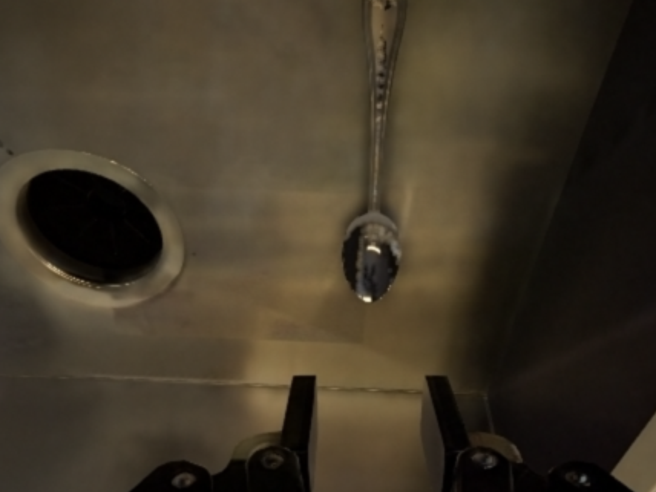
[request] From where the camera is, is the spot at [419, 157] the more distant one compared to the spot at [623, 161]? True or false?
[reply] true
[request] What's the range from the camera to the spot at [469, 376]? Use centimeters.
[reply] 41.2
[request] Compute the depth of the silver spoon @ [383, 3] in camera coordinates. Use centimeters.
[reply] 25.7
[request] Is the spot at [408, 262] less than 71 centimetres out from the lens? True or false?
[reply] true
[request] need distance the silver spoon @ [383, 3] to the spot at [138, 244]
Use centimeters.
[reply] 22.6
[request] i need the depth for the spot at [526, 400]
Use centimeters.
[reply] 33.8
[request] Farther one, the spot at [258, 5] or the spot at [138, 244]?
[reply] spot at [138, 244]
